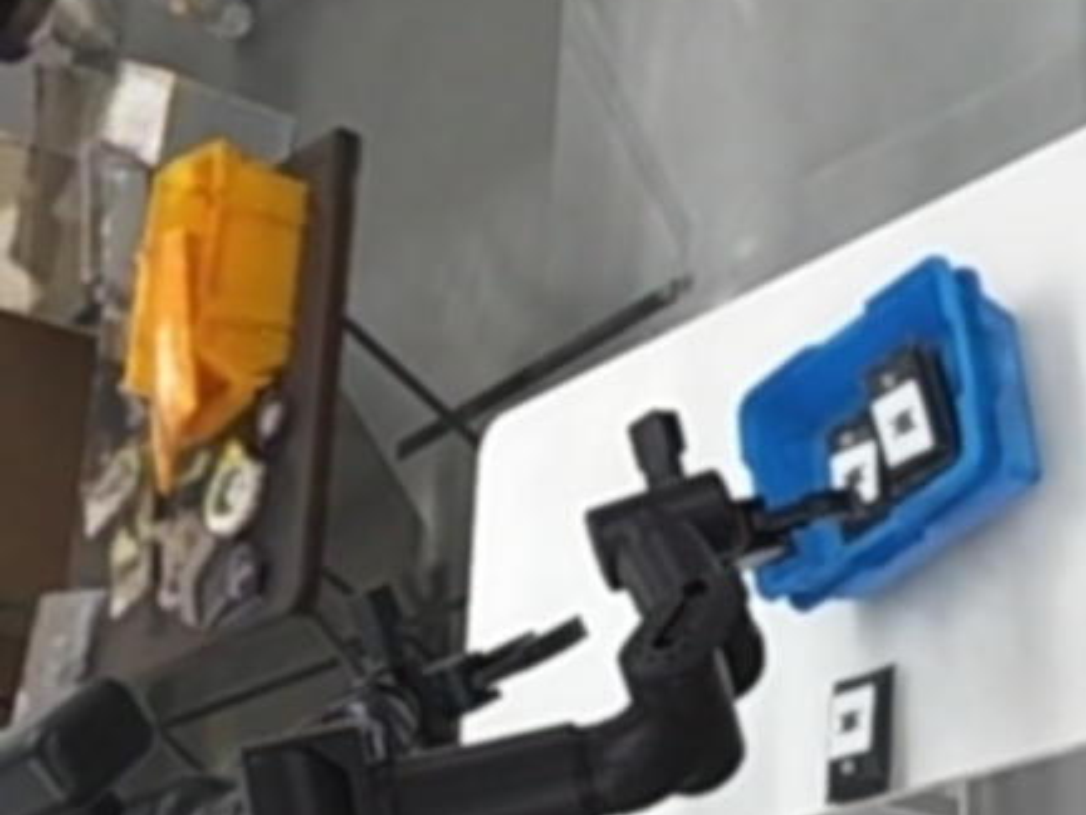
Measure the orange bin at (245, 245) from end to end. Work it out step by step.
Real span ≈ 46.5 cm
Edge pixels: (193, 480), (231, 148)
Span in the image = √((231 − 193)² + (480 − 148)²) = 334 px
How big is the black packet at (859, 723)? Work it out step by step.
Real span ≈ 12.8 cm
Edge pixels: (859, 674), (859, 801)
Span in the image = 801 − 674 = 127 px
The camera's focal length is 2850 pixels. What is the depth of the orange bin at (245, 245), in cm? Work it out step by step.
Depth = focal length × real span ÷ span in the image = 2850 × 46.5 ÷ 334 = 396.8 cm
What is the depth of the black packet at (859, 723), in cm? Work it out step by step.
Depth = focal length × real span ÷ span in the image = 2850 × 12.8 ÷ 127 = 287.2 cm
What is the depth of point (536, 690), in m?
3.226
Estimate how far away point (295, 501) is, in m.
3.836
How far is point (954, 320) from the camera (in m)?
2.627
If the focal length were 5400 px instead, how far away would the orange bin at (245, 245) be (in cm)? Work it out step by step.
Depth = focal length × real span ÷ span in the image = 5400 × 46.5 ÷ 334 = 751.8 cm
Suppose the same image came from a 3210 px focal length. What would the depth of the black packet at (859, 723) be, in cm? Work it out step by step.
Depth = focal length × real span ÷ span in the image = 3210 × 12.8 ÷ 127 = 323.5 cm
